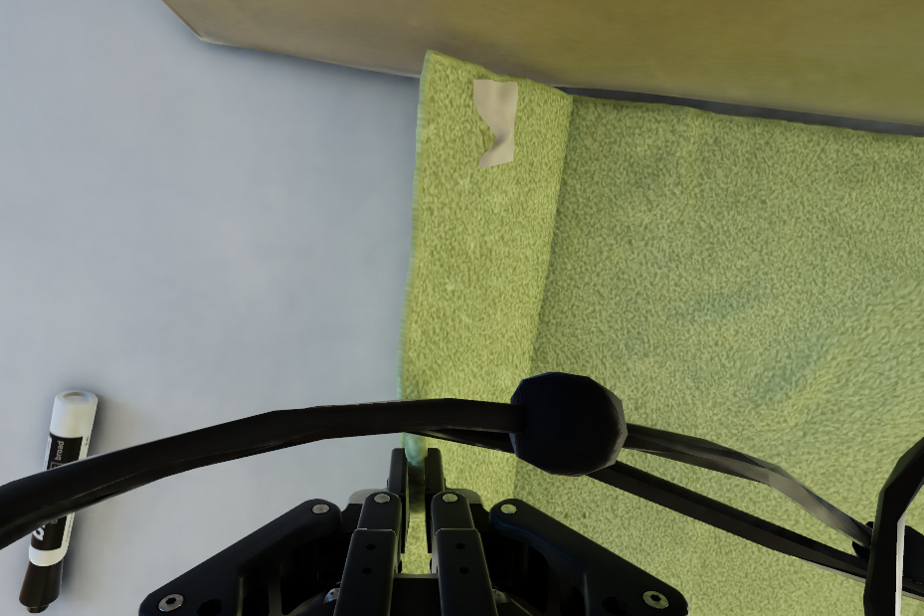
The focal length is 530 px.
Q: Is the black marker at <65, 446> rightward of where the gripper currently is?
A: no
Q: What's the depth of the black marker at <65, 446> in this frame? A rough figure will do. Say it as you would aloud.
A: twenty-seven centimetres
